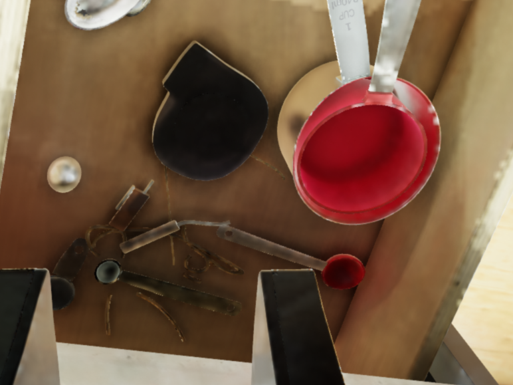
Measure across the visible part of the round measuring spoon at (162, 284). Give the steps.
Physical size ≈ 10.1 cm
Endpoints: (95, 268), (241, 304)
Apparent size = √((241 − 95)² + (304 − 268)²) = 150 px
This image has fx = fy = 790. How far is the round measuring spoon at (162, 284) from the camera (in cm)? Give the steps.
Distance = focal length × physical size ÷ apparent size = 790 × 10.1 ÷ 150 = 53.2 cm
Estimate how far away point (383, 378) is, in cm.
40.9
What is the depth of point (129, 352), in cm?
37.4
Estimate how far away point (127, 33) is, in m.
0.426
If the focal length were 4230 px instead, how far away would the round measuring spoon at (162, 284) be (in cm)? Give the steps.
Distance = focal length × physical size ÷ apparent size = 4230 × 10.1 ÷ 150 = 284.8 cm
